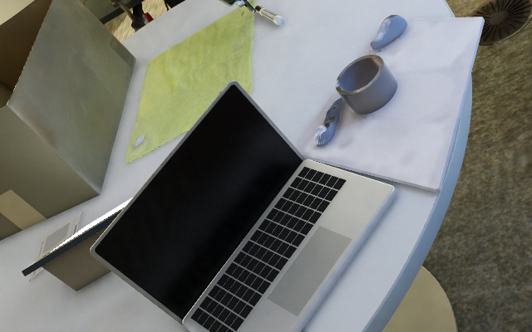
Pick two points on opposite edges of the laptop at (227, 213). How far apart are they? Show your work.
Actual span ≈ 30.6 cm
Edge pixels: (159, 165), (332, 287)
Span in the image = √((332 - 159)² + (287 - 165)²) = 212 px
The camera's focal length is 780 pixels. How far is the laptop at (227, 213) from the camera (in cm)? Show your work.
Depth = focal length × actual span / span in the image = 780 × 30.6 / 212 = 112.6 cm
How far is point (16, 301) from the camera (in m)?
1.52
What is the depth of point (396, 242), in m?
1.04
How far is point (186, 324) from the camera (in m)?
1.17
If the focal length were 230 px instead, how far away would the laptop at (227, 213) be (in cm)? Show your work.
Depth = focal length × actual span / span in the image = 230 × 30.6 / 212 = 33.2 cm
